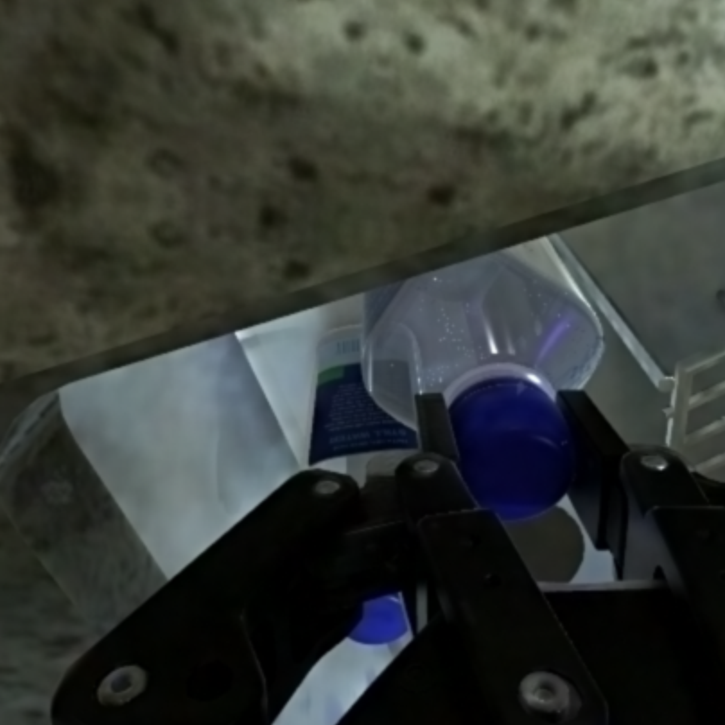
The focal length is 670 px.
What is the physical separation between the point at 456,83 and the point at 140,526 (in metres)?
0.194

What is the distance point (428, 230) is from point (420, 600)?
7.1 centimetres

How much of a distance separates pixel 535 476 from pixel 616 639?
0.215 ft

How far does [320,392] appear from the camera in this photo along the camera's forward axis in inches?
13.20

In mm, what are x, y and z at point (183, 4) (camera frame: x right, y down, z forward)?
(-31, -63, 115)

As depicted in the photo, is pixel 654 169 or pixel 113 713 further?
pixel 654 169

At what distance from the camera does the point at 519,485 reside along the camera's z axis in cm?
15.3

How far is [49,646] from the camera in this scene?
0.201 metres

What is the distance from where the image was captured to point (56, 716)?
79 mm

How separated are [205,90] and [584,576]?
1.546ft

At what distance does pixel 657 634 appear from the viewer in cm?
8.8

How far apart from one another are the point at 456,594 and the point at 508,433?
0.065 m

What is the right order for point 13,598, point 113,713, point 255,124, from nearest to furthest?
point 113,713 < point 255,124 < point 13,598

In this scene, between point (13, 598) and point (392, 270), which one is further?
point (13, 598)

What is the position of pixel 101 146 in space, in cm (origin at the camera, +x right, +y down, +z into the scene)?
(-5.0, -4.2, 12.8)

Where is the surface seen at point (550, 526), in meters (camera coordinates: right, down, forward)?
(0.131, 0.113, 0.471)

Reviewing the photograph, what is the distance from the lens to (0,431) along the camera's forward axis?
16.3 cm

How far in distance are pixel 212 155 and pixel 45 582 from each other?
0.416ft

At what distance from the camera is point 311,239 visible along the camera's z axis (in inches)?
5.44

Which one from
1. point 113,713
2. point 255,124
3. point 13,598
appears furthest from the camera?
point 13,598

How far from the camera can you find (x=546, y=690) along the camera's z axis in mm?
72

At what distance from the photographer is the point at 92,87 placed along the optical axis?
0.403 ft
